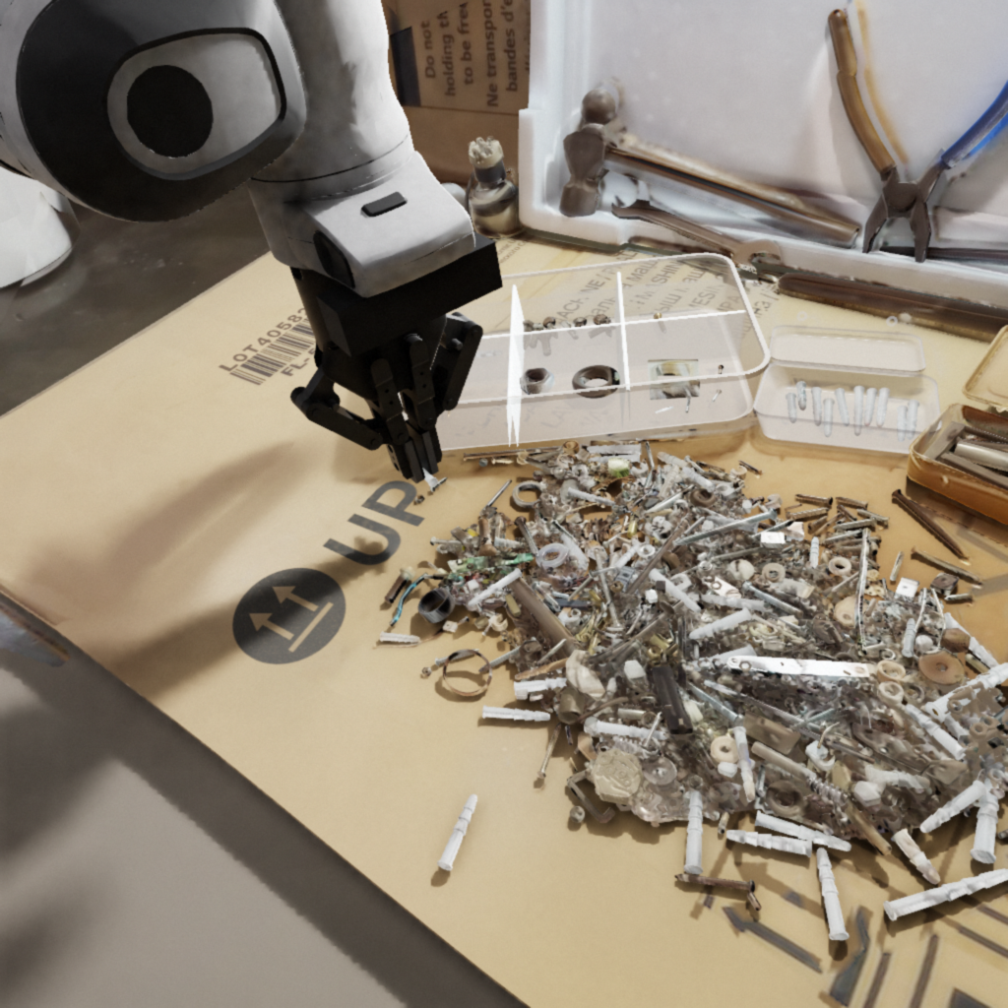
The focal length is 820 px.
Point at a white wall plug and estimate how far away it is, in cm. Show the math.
Pixel: (988, 810)
Edge pixels: (982, 862), (987, 777)
Apparent size = sqrt((987 - 982)^2 + (862 - 777)^2) = 85 px
Real size: about 4.3 cm
Depth = focal length * real size / apparent size = 820 * 4.3 / 85 = 41.5 cm
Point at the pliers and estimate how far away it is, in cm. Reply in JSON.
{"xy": [898, 195], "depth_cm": 70.1}
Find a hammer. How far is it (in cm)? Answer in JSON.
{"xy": [583, 165], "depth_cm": 84.4}
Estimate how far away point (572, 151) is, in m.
0.844
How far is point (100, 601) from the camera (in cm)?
58.3
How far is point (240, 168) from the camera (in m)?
0.347
